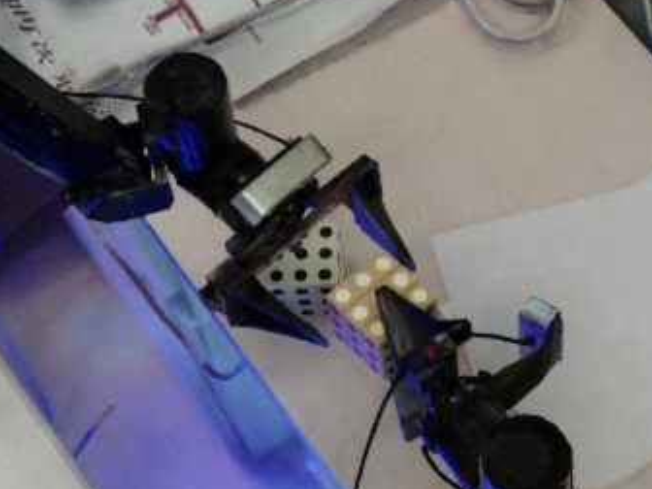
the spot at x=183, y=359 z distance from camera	2.40 m.
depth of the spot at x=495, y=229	1.59 m.
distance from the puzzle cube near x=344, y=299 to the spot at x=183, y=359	1.07 m.
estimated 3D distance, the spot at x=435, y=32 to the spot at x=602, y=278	0.29 m.
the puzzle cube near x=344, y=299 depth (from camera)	1.36 m.
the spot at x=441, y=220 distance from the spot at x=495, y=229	0.05 m.
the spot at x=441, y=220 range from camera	1.61 m.
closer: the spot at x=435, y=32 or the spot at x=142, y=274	The spot at x=435, y=32.
